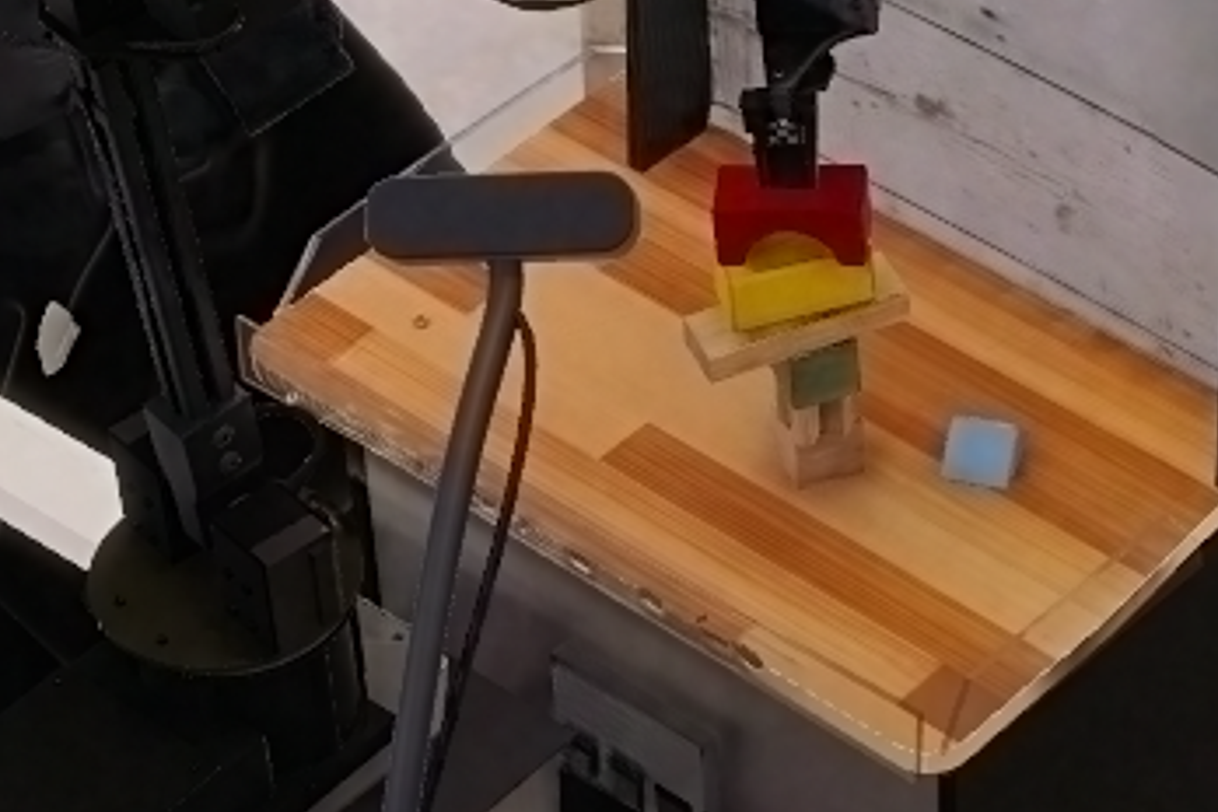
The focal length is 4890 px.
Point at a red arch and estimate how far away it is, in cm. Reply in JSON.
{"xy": [834, 194], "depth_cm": 195.4}
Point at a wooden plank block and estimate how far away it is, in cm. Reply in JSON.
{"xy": [715, 358], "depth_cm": 197.8}
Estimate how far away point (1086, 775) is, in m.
2.048
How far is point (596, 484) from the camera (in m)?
2.065
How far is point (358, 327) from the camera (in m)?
2.147
